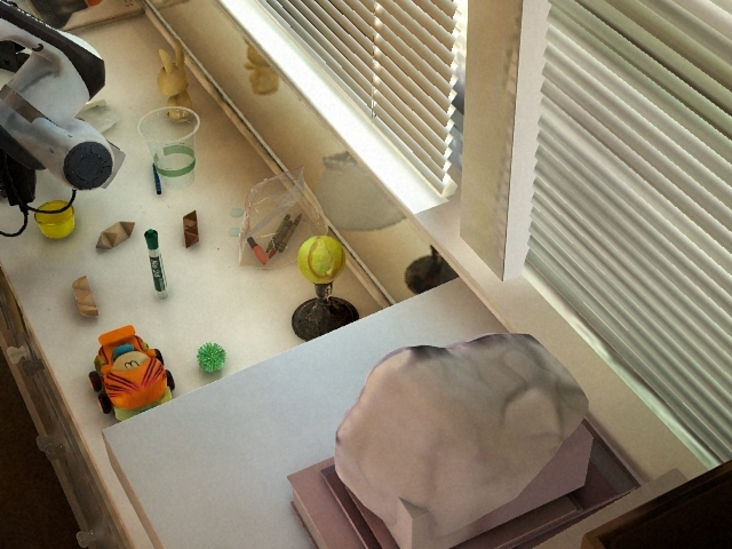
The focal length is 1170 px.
the point at (145, 92) or the point at (499, 365) in front: The point at (499, 365)
depth to the clear plastic bag at pixel (279, 229): 168 cm
the plastic cup at pixel (167, 156) camera range: 180 cm
the orange toy car at pixel (132, 381) distance from viewpoint: 149 cm
front-most of the point at (86, 0), the point at (207, 365): The point at (207, 365)
sensor-to-point at (506, 212) distance: 121 cm
point-to-point distance the orange toy car at pixel (132, 381)–the point at (207, 365): 11 cm
range to the point at (469, 223): 129 cm
